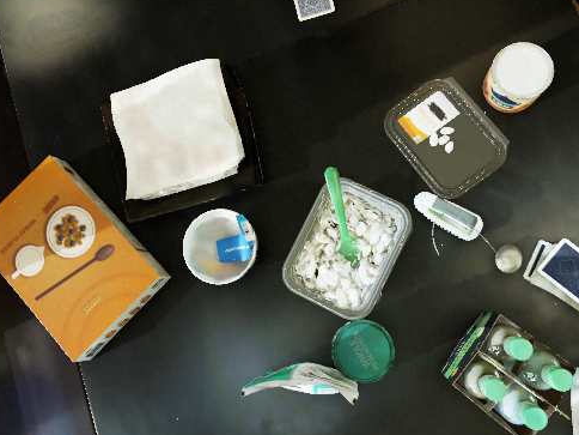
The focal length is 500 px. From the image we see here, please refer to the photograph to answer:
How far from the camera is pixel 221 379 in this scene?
31.07 inches

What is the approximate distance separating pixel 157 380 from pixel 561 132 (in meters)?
0.747

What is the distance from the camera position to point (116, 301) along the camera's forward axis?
77.9cm

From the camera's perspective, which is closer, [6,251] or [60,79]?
[6,251]

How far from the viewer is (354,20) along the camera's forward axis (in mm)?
842

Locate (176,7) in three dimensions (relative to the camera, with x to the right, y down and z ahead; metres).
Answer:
(-0.203, -0.376, 0.897)

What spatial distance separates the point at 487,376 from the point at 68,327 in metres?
0.614

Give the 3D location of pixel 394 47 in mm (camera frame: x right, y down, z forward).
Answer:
(173, -281, 825)

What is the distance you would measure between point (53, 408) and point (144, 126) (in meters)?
0.727

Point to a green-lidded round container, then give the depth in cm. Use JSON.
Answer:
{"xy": [359, 357], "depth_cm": 69.7}

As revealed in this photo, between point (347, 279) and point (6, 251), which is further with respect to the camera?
point (6, 251)

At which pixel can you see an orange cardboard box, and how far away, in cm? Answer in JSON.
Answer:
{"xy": [47, 255], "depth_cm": 80.8}

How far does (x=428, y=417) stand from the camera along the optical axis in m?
0.734

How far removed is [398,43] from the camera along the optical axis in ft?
2.705

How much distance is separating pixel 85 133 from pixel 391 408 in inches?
27.18

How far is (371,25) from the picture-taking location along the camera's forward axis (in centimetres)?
83.6

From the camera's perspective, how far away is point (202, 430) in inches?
30.79

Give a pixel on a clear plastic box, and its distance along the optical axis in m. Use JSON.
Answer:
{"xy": [373, 297], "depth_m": 0.705}

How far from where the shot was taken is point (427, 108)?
0.797 m

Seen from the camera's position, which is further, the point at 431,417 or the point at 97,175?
the point at 97,175
